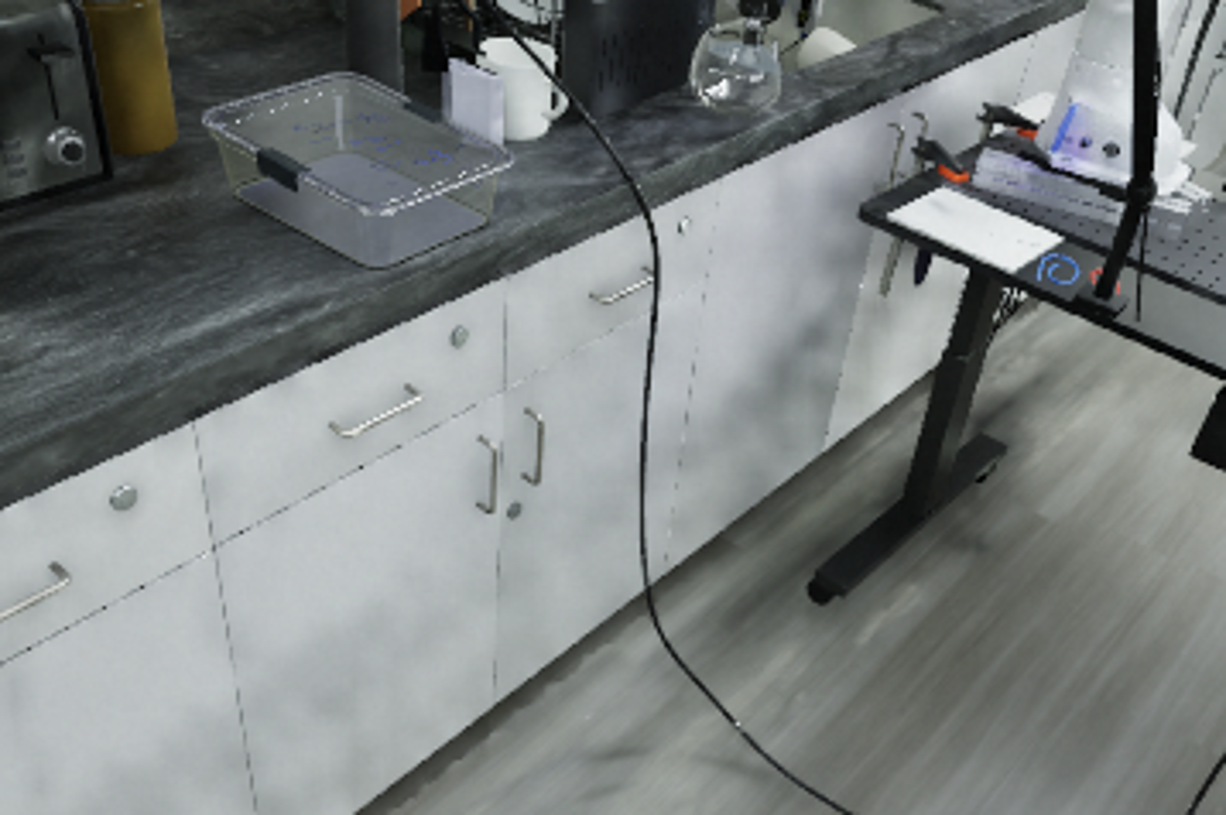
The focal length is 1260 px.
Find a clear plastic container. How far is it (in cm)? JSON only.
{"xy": [309, 159], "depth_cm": 124.5}
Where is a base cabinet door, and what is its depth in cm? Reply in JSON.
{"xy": [316, 666], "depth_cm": 143.8}
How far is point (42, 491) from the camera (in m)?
1.029
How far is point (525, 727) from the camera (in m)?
1.936
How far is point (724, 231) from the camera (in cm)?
170.9
